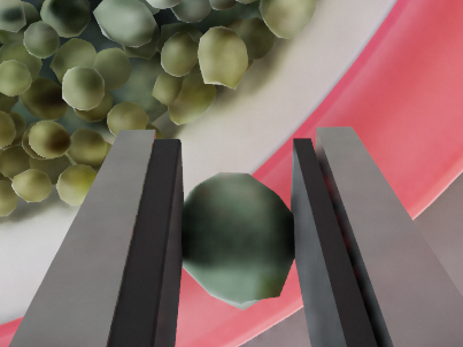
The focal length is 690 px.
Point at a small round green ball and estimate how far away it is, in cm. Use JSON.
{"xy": [232, 229], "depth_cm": 7.2}
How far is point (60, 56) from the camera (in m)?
0.181
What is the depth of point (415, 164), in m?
0.130
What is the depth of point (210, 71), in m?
0.169
